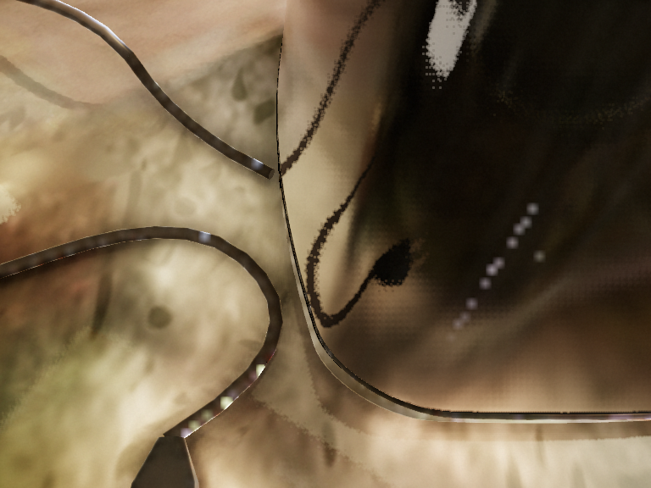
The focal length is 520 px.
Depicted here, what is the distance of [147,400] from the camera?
153mm

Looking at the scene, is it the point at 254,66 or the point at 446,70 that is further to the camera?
the point at 254,66

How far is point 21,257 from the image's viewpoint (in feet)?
0.548

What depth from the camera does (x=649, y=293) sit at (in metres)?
0.084

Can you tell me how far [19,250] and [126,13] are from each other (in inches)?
4.70

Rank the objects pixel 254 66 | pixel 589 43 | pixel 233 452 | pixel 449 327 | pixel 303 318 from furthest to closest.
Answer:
pixel 254 66 → pixel 303 318 → pixel 233 452 → pixel 449 327 → pixel 589 43

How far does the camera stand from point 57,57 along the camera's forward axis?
0.214 m

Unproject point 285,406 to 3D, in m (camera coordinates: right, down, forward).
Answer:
(-0.012, 0.048, 0.154)

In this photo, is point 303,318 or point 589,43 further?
point 303,318

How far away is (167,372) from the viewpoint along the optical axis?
157 mm

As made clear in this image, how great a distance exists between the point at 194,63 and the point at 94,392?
13.7 centimetres

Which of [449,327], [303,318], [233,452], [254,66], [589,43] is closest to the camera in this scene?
[589,43]

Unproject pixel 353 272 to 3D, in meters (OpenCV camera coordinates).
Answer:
(0.006, 0.006, 0.107)

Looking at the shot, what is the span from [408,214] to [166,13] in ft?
0.641

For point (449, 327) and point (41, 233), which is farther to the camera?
point (41, 233)

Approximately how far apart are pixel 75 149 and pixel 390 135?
0.511ft

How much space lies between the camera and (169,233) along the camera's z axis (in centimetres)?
17.4

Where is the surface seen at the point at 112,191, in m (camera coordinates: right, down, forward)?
(-0.076, -0.019, 0.186)

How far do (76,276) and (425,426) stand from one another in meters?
0.120

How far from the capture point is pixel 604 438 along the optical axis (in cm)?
15.6

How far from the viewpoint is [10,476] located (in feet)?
0.463

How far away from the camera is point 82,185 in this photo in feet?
0.610

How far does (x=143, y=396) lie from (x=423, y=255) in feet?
0.346
